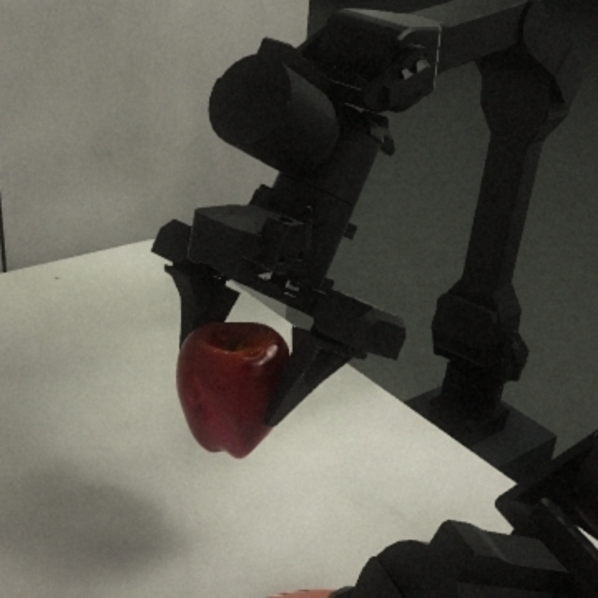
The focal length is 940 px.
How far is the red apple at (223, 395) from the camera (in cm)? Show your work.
Physical size ≈ 9.0 cm
Edge pixels: (211, 451), (241, 322)
Size in pixels = √((241 - 211)² + (451 - 322)²) = 132 px
Distance from the camera = focal length · physical size / size in pixels = 940 · 9.0 / 132 = 64.1 cm
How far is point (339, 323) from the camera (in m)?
0.580
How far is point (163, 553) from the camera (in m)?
0.658
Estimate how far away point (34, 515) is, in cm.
67.7
